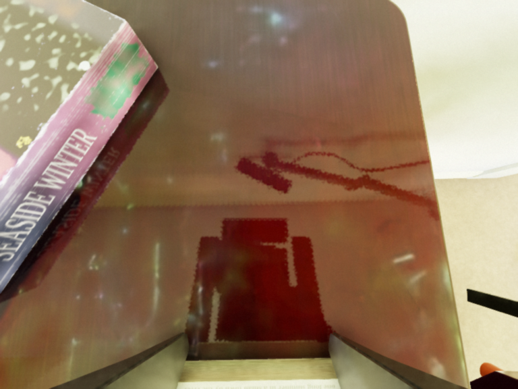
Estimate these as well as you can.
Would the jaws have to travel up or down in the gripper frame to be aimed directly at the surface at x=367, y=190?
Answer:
Up.
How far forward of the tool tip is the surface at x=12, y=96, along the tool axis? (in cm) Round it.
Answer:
Approx. 4 cm.
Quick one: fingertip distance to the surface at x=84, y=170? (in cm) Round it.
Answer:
Approx. 14 cm.
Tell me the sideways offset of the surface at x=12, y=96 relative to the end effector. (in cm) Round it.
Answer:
Left by 12 cm.
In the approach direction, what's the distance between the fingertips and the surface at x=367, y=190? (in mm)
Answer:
Approx. 45 mm.
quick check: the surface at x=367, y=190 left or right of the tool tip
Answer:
Right.
